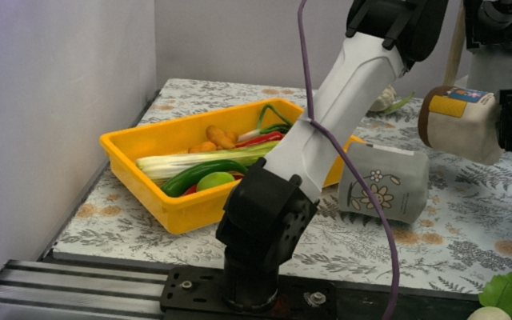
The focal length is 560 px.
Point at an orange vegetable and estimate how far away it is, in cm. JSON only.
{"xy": [222, 143], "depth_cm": 95.8}
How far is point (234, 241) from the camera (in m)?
0.62
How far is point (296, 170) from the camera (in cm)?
59.7
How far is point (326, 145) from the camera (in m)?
0.61
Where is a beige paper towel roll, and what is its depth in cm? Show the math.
Pixel: (470, 130)
Opposite edges: (456, 155), (471, 89)
Span in pixels = √((471 − 456)² + (155 − 89)²) = 68 px
Physical span ≈ 10.9 cm
Depth = focal length × physical span / span in pixels = 560 × 10.9 / 68 = 89.8 cm
